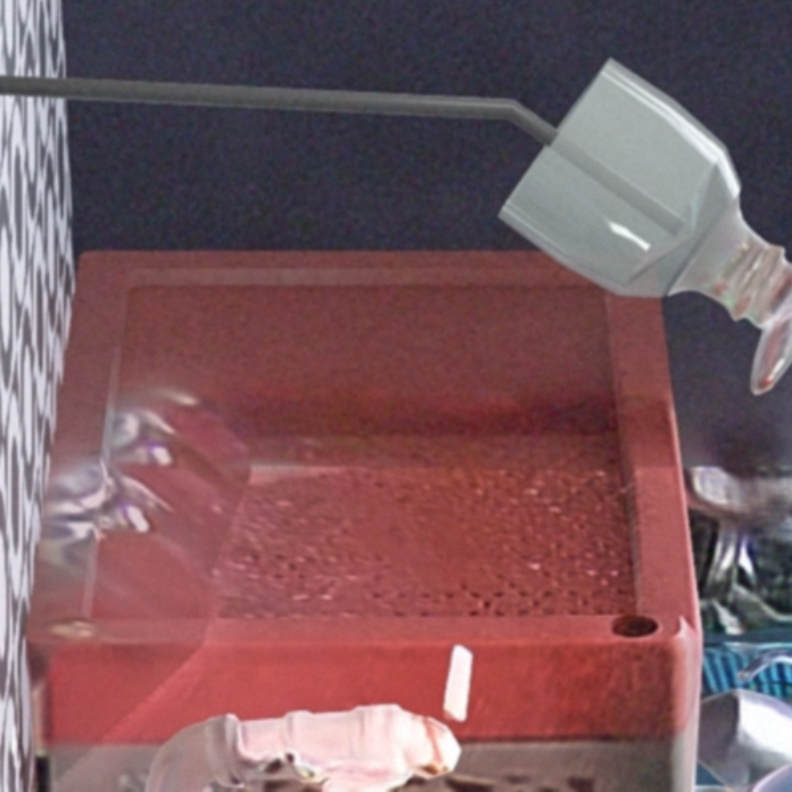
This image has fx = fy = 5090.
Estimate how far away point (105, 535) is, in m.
2.360
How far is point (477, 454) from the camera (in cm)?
245.5
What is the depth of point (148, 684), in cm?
224.7
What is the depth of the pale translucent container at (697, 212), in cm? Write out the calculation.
Physical span ~ 6.3 cm
Edges: (638, 297), (731, 164)
Span in pixels = sqrt((731 - 638)**2 + (297 - 164)**2) = 162 px
Distance = focal length * physical span / span in pixels = 5090 * 6.3 / 162 = 197.9 cm
